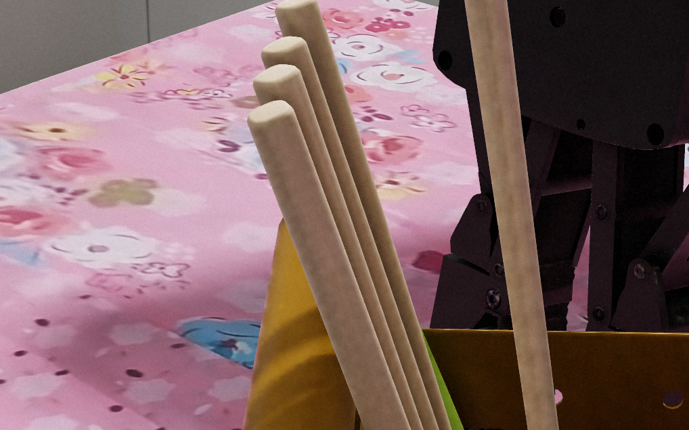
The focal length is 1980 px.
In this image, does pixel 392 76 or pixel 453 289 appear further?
pixel 392 76

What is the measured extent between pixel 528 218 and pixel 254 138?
0.195 ft

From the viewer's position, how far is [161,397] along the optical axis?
2.121ft

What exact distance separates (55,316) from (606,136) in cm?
29.0

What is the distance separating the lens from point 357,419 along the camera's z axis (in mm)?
317

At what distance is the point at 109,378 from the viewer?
0.659 meters

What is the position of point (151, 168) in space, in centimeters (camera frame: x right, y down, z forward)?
(-8.0, -1.9, 82.2)

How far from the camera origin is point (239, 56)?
3.107 feet

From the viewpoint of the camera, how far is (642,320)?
1.582 ft

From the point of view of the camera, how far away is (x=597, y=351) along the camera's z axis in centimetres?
40.8

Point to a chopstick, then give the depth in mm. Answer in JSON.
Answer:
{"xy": [493, 80], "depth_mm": 311}

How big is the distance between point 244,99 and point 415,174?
0.375 feet

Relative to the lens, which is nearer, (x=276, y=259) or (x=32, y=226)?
(x=276, y=259)

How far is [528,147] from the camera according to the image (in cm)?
50.3

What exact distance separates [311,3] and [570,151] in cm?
19.6

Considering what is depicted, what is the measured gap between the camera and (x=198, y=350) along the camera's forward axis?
67.6 cm

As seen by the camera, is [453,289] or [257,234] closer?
[453,289]

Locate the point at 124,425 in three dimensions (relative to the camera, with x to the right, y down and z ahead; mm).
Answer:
(-70, 67, 631)
